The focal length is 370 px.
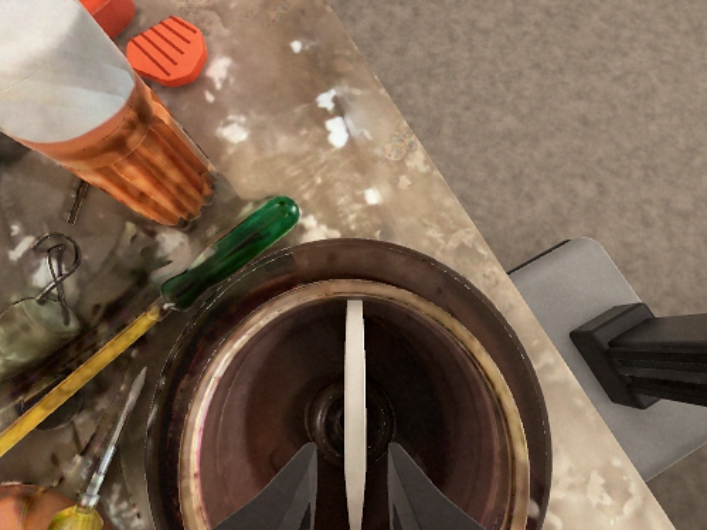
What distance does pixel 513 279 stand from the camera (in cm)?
80.8

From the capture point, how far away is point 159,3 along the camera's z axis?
0.279 metres

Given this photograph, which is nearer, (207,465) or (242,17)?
(207,465)

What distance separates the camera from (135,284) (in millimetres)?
235

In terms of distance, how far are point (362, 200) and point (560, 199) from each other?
1.005 meters

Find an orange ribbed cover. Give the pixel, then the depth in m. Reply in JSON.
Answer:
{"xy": [157, 55], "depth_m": 0.258}

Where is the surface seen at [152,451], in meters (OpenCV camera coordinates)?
(-0.097, 0.090, 0.182)

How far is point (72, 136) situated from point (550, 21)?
1.464 metres

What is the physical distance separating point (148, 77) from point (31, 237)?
0.132 meters

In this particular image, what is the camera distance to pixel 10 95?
118 millimetres

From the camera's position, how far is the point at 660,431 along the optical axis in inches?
28.68

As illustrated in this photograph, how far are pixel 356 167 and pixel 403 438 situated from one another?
168 mm

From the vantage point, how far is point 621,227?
3.367 feet

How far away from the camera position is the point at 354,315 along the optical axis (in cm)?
18.4

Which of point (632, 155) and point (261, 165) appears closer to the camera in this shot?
point (261, 165)

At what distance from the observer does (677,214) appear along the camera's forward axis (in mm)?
1030

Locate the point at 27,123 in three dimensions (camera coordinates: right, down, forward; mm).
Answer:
(-114, -50, 130)

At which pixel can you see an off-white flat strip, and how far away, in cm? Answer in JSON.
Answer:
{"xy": [350, 458], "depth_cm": 18.1}

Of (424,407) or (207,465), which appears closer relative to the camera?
(207,465)

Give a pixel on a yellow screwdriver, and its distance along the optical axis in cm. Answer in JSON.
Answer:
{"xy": [72, 520], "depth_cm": 18.1}

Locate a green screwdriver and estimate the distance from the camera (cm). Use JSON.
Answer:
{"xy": [255, 228], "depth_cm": 21.6}
